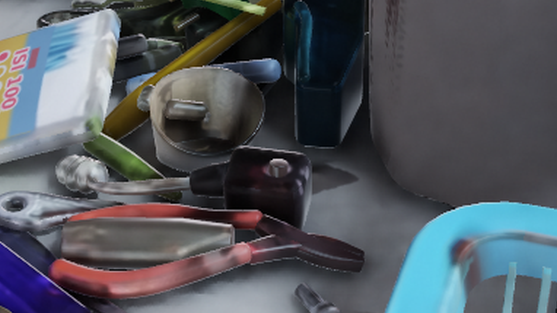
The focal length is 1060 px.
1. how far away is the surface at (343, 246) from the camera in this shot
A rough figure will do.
42 cm
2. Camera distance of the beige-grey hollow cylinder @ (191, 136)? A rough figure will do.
49 cm
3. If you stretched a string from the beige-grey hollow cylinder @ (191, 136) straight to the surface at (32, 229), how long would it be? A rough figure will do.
9 cm
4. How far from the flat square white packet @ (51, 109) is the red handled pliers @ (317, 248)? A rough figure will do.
14 cm
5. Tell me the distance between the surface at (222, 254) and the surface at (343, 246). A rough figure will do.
5 cm
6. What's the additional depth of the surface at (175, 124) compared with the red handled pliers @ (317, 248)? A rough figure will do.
7 cm
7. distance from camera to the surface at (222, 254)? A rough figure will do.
41 cm
